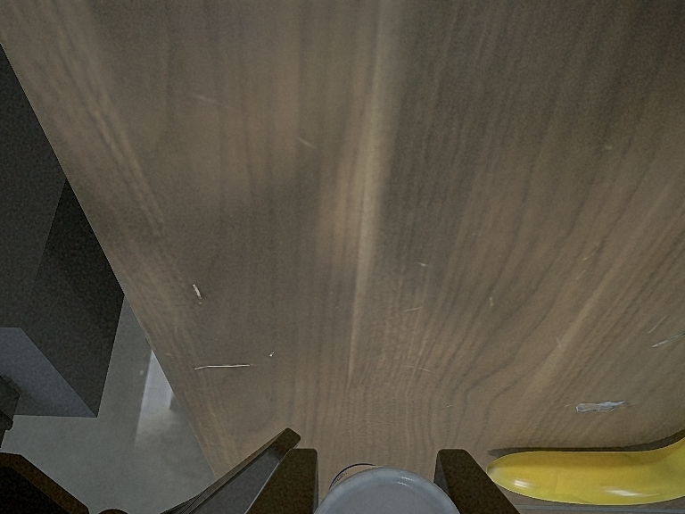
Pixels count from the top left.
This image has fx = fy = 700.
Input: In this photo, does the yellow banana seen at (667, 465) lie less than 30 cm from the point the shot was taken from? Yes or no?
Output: no
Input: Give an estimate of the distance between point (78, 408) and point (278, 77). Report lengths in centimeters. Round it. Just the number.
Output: 34
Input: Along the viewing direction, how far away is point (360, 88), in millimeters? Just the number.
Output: 211
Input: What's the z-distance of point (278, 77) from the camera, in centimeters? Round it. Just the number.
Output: 21
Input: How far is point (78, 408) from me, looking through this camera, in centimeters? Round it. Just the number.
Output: 47
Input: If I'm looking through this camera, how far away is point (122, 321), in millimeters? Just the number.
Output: 1005
